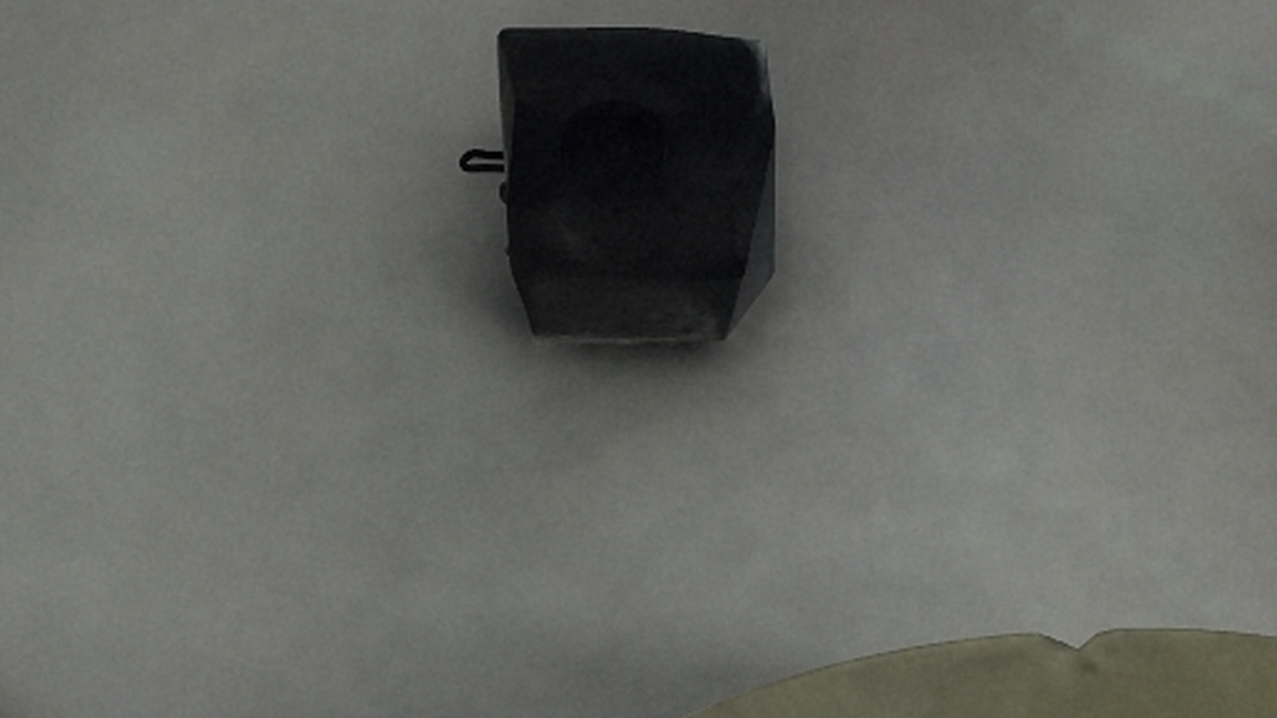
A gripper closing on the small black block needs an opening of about 5.7 cm.
